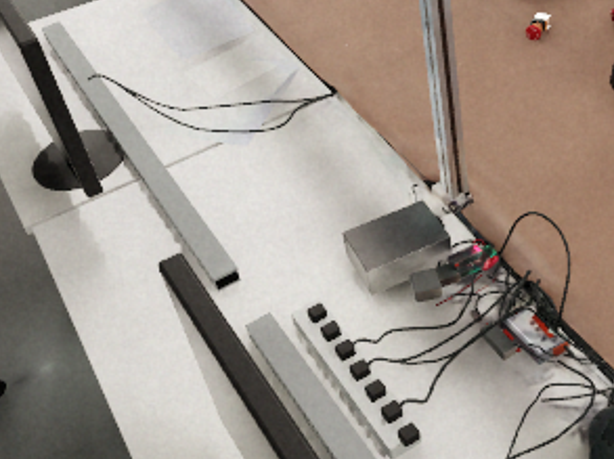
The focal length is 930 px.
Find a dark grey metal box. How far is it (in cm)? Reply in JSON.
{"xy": [418, 233], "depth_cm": 171.7}
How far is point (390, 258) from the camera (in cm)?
167.6
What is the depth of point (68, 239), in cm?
186.6
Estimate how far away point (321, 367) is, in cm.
159.4
